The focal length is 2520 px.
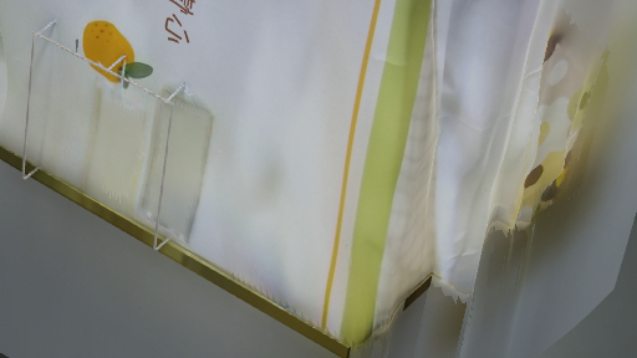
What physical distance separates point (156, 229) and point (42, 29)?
33.6 centimetres

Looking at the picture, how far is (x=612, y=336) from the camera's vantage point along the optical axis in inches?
189.95

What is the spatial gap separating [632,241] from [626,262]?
6.9 centimetres

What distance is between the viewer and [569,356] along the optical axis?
476.6 cm

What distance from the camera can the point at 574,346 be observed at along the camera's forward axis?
15.711ft

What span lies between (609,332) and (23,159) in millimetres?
1487

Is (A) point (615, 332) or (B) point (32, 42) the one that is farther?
(A) point (615, 332)

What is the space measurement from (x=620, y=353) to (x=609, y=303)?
137 mm

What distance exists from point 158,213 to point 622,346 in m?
1.42

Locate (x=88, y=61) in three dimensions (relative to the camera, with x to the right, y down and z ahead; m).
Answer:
(-0.327, -0.167, 3.592)

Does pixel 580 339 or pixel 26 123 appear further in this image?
pixel 580 339

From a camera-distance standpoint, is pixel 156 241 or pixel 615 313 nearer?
pixel 156 241

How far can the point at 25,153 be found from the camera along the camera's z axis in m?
3.77

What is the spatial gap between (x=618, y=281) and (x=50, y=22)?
1.68 metres

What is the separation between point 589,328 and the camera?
4832 mm

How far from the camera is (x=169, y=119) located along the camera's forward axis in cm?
356.3

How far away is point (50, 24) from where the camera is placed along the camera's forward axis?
3.64 m

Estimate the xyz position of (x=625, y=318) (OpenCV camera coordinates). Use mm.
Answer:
(592, 270, 4868)

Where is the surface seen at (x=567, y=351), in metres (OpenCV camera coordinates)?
(0.472, 0.326, 4.776)

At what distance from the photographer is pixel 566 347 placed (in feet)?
15.69

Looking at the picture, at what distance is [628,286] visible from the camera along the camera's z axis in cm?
494.1
